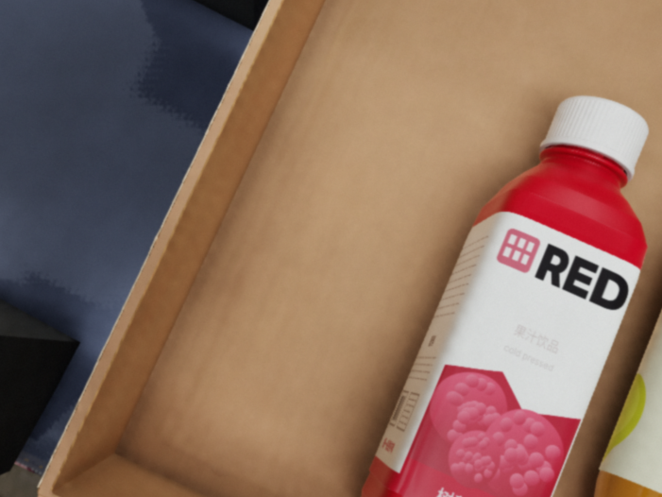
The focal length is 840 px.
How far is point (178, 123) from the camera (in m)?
0.850
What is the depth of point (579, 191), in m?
0.321
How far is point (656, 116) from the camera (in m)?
0.384
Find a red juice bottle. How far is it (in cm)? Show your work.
Location: (494, 368)
Edge pixels: (431, 322), (593, 390)
Apparent span = sqrt((593 - 431)^2 + (390 - 322)^2) = 176 px
Actual span: about 6.7 cm
Depth = focal length * actual span / apparent span = 840 * 6.7 / 176 = 32.0 cm
